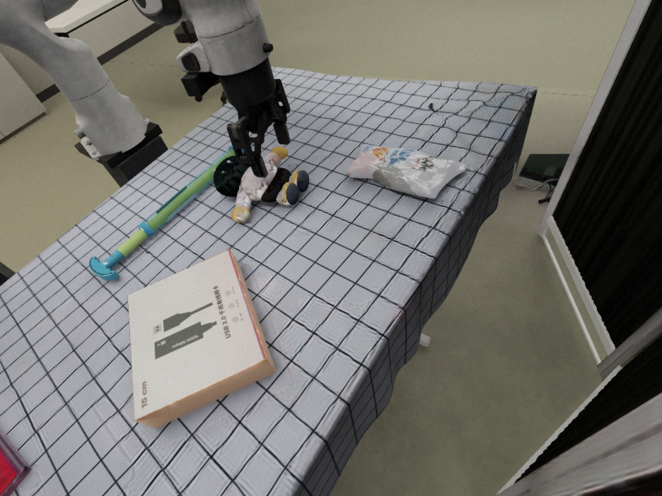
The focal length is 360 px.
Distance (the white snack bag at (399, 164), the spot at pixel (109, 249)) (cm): 56.5
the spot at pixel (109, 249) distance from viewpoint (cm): 66.0
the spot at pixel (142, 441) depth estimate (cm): 40.4
